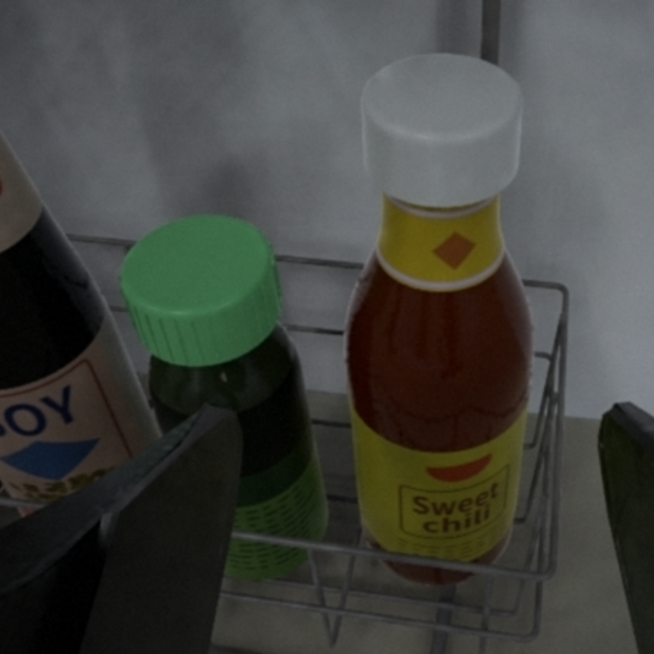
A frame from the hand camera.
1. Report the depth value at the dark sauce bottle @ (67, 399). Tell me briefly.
The depth of the dark sauce bottle @ (67, 399) is 9.2 inches.
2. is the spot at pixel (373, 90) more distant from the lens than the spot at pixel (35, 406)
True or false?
False.
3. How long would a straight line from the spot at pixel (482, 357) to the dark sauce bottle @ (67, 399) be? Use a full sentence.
The distance separating the spot at pixel (482, 357) and the dark sauce bottle @ (67, 399) is roughly 4.5 inches.
